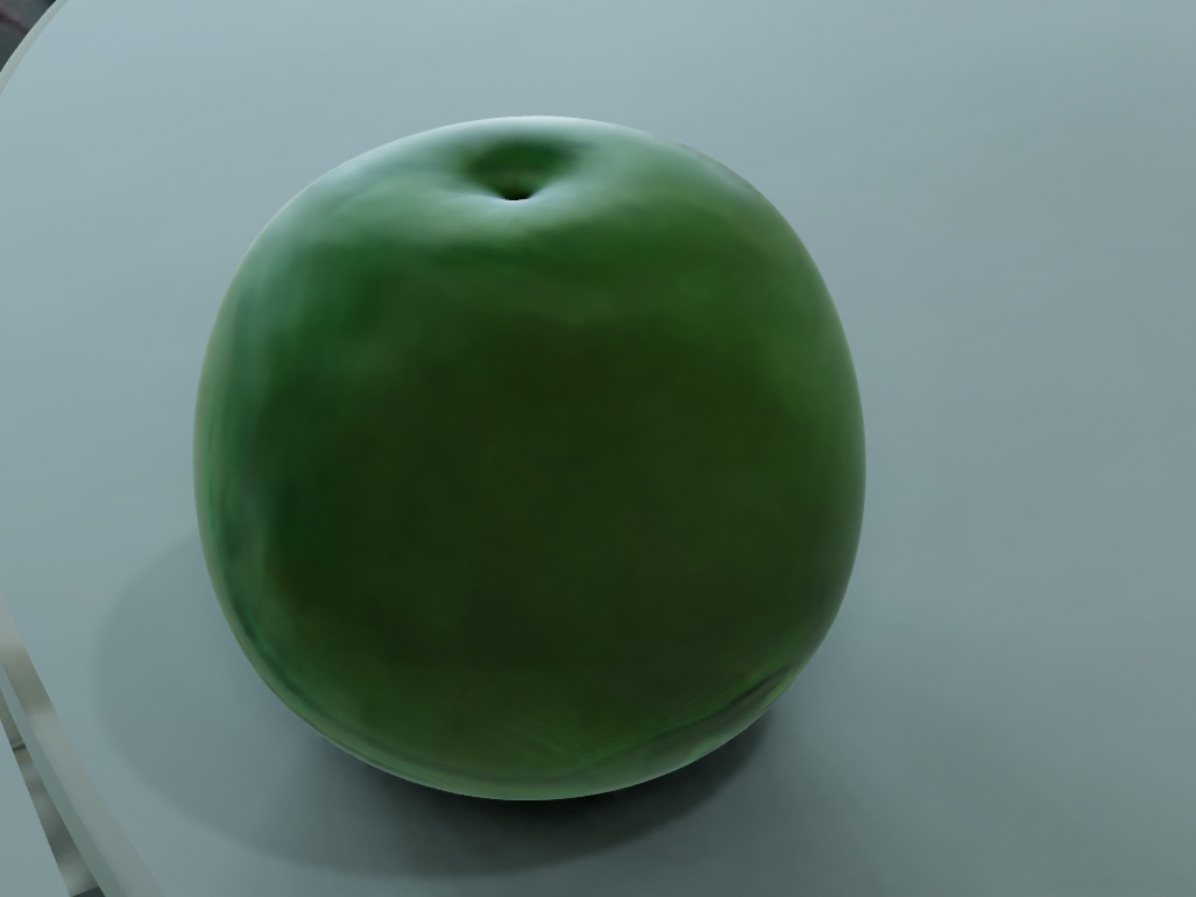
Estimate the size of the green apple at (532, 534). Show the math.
True span ≈ 7.8 cm
Edge pixels: (513, 116), (545, 800)
Apparent span = √((545 - 513)² + (800 - 116)²) = 685 px
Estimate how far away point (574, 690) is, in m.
0.212
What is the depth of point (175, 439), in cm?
32.0
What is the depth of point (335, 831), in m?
0.239
